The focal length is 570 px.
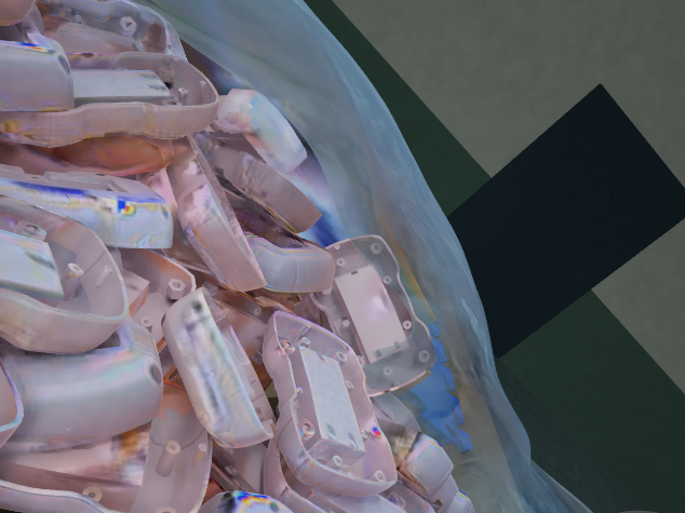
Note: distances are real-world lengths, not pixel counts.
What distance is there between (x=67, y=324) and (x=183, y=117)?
113 millimetres

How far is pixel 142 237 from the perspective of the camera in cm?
19.9

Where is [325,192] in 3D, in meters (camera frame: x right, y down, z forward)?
(-0.011, -0.043, 0.387)

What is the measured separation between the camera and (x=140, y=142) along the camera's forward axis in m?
0.235

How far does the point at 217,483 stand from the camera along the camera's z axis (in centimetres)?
20.3

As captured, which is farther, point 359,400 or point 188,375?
point 359,400

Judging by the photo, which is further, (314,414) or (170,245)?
(314,414)

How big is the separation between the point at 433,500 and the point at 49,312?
0.205 m

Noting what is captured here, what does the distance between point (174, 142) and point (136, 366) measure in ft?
0.428

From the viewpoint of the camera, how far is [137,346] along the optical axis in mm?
166

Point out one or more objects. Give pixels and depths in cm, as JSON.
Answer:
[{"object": "pale pink housing", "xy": [124, 91], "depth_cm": 23.1}]

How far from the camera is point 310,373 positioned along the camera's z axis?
0.843ft

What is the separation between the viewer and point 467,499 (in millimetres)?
287

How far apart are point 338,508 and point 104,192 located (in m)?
0.147

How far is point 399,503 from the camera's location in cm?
25.5

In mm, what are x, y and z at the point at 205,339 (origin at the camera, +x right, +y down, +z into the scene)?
(-42, 26, 174)

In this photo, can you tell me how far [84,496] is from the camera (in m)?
0.139

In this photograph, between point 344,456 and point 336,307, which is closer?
point 344,456
